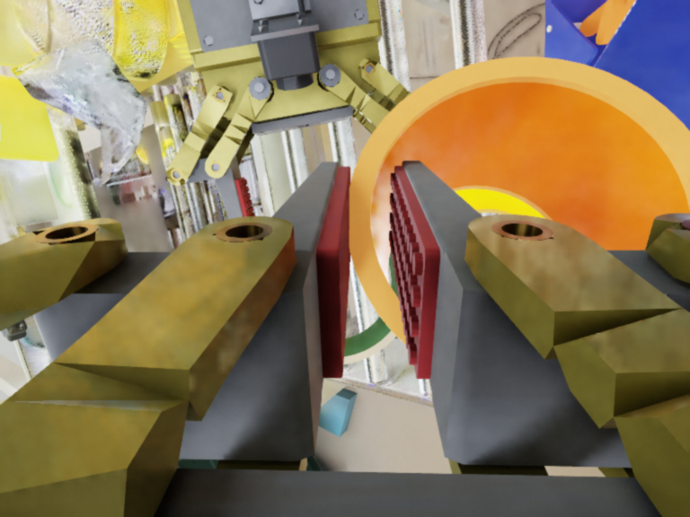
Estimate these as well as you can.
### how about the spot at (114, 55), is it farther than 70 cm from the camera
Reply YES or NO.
NO

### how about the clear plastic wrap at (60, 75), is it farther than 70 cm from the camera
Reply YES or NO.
NO

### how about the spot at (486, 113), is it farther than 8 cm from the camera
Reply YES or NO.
YES

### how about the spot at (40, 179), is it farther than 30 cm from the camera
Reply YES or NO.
YES

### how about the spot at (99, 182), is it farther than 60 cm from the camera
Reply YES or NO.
YES

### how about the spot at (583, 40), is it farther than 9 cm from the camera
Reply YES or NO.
YES

